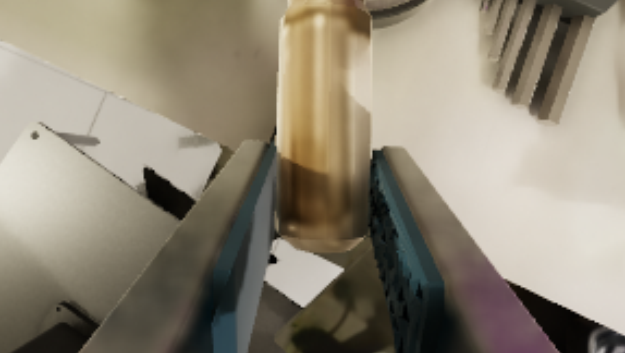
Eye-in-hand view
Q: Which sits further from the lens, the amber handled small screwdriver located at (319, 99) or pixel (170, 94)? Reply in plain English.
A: Comparing the amber handled small screwdriver located at (319, 99) and pixel (170, 94), the more distant object is pixel (170, 94).
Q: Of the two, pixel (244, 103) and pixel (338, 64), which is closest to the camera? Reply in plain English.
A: Measured from the camera, the closer of pixel (244, 103) and pixel (338, 64) is pixel (338, 64).
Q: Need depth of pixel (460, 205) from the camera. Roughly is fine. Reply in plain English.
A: The estimated depth of pixel (460, 205) from the camera is 17 centimeters.
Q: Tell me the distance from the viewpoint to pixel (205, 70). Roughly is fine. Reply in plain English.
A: In this image, the depth of pixel (205, 70) is roughly 17 centimeters.
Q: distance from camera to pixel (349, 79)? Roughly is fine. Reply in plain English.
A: In camera coordinates, pixel (349, 79) has a depth of 8 centimeters.
